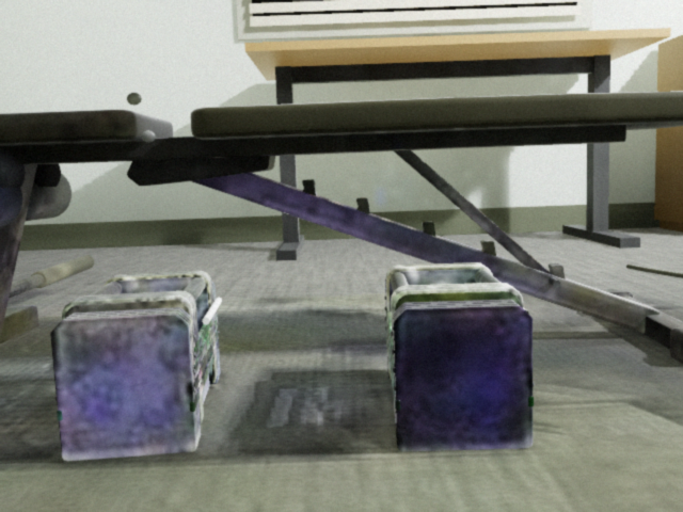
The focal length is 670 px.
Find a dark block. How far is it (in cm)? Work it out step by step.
Pixel: (482, 363)
Edges: (387, 359), (532, 354)
Span in the image = sqrt((532 - 387)^2 + (359 - 354)^2) = 145 px
Physical span: about 15.6 cm
Depth = focal length * physical span / span in the image = 670 * 15.6 / 145 = 72.1 cm
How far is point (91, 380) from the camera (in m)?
0.706
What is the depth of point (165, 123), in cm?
120.6
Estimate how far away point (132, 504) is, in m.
0.617
